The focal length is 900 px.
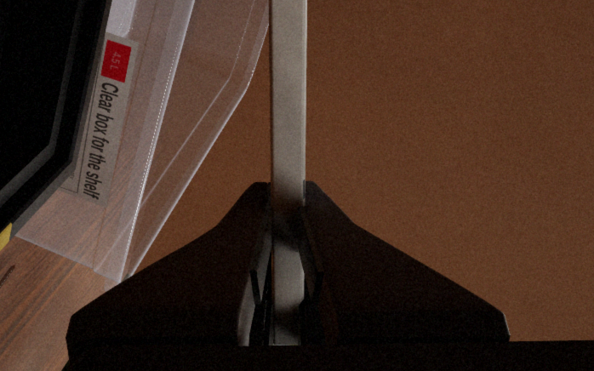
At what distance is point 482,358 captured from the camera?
10.2 centimetres

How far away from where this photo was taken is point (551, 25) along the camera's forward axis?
91.2cm

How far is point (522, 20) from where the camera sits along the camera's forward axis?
913 millimetres

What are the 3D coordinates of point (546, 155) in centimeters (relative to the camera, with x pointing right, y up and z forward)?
(26.4, 3.2, 96.1)

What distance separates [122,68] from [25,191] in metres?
0.110

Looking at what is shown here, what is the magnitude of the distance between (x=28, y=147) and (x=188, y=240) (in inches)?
30.71

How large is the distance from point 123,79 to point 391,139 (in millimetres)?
630

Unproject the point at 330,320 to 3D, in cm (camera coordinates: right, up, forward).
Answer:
(0.4, -1.7, 11.6)

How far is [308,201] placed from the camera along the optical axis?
0.533 ft

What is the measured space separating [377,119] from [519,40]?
0.168m

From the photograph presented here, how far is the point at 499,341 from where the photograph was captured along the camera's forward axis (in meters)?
0.105

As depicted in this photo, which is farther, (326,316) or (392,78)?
(392,78)

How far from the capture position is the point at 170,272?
0.401ft

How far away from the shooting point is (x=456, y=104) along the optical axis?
0.953 m

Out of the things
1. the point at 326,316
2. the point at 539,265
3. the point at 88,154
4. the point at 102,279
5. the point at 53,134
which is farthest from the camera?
the point at 539,265

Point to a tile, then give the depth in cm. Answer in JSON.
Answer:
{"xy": [287, 93], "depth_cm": 14.7}

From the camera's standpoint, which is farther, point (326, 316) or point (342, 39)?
point (342, 39)

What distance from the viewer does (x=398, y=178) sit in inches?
39.06
